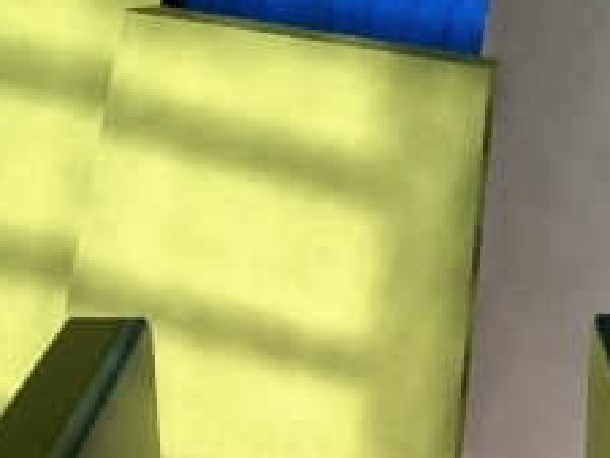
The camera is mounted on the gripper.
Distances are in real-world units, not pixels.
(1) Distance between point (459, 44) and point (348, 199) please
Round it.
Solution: 3cm
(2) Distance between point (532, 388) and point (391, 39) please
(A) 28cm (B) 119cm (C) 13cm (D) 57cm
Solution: (C)
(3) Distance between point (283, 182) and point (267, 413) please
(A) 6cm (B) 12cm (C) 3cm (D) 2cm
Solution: (C)
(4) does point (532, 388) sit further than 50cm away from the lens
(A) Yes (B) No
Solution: (B)
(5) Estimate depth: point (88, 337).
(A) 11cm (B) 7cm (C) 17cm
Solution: (A)
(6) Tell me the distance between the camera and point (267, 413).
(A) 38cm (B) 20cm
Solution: (B)
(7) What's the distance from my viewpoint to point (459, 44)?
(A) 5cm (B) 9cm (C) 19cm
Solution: (C)
